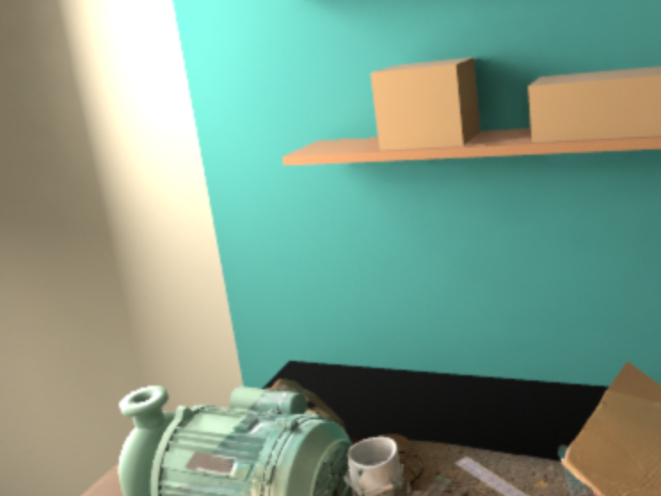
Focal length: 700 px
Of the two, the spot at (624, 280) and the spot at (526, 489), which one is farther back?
The spot at (624, 280) lies farther out.

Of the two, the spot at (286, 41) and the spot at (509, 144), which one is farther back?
The spot at (286, 41) lies farther out.

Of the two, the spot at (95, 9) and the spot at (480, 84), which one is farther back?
The spot at (95, 9) lies farther out.

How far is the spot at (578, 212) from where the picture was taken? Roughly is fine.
It's roughly 1.6m from the lens.

